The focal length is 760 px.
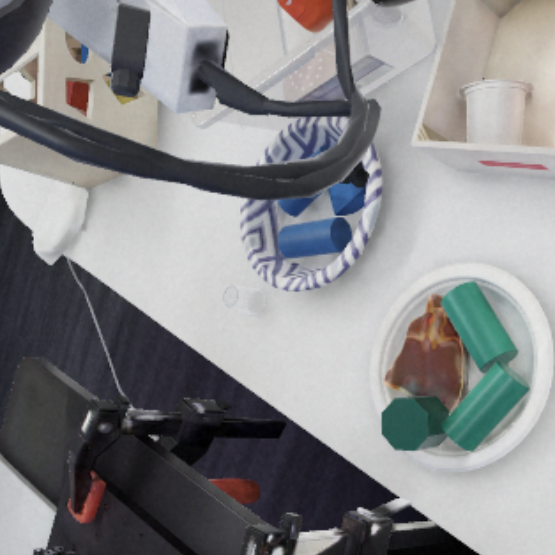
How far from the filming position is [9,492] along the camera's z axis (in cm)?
69.0

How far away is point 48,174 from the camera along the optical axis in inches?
36.13

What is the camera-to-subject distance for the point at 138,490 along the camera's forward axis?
22.61 inches

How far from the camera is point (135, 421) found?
585 mm

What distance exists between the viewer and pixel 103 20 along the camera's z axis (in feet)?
1.162

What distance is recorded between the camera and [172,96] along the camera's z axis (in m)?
0.331

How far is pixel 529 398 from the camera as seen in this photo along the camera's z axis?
0.506m

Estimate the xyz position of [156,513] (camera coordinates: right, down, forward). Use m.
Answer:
(-0.093, 0.181, 0.556)

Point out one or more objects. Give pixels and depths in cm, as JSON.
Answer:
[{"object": "green cylinder", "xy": [486, 409], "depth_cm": 50.9}]

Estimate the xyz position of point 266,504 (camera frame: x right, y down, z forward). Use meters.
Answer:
(-0.028, 0.522, 1.670)

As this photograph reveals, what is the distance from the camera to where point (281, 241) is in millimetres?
676
